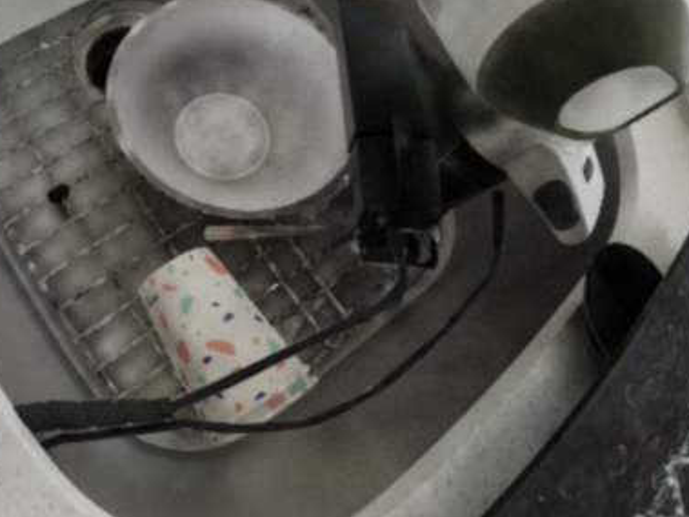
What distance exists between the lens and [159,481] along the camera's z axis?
10.38 inches

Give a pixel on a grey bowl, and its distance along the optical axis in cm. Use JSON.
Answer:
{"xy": [184, 91], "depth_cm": 41.0}

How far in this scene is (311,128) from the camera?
1.414 feet

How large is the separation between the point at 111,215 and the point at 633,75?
38.3cm

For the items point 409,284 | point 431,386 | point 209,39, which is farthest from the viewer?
point 409,284

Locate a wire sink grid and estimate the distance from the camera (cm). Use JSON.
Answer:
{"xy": [60, 195], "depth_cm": 35.6}

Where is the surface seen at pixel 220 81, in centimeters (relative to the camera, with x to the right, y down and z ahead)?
(-10.7, -15.8, 42.5)

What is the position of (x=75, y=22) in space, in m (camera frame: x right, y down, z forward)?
(-0.255, -0.235, 0.413)

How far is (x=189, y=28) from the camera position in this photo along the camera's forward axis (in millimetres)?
382

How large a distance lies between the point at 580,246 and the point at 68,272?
1.275ft

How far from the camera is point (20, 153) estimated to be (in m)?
0.368

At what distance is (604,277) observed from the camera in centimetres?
23.9

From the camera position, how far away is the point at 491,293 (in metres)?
0.367

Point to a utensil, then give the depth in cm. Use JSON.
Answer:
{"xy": [240, 230], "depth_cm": 40.6}

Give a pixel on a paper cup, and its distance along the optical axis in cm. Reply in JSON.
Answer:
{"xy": [280, 405], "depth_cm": 30.6}

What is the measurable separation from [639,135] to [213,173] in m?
0.334

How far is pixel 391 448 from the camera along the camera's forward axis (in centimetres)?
24.6

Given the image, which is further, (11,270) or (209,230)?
(209,230)

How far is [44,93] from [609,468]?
489 mm

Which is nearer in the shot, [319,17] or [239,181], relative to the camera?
[239,181]

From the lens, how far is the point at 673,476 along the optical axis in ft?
0.425
